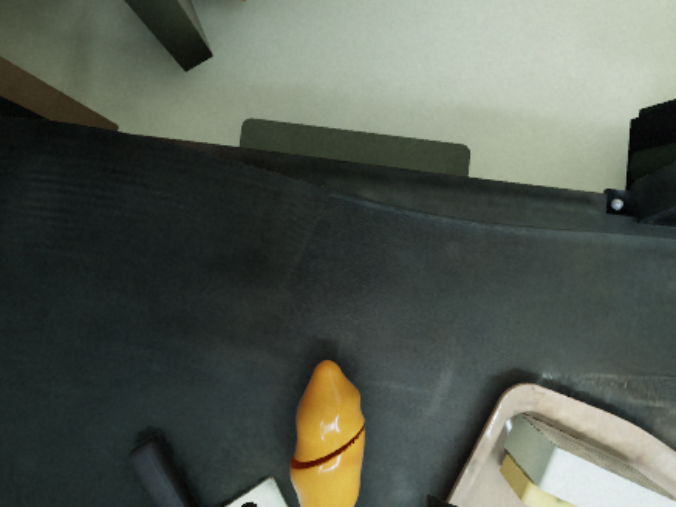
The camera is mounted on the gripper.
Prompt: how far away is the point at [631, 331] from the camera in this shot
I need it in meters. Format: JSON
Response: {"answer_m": 0.182}

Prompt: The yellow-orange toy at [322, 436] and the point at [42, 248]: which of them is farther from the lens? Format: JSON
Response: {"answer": "point at [42, 248]"}

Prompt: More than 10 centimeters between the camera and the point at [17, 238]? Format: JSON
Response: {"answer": true}

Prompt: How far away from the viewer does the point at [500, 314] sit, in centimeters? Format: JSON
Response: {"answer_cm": 18.4}

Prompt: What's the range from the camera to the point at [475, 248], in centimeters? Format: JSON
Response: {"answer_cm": 18.5}

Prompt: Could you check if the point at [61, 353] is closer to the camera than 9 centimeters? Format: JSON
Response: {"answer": false}

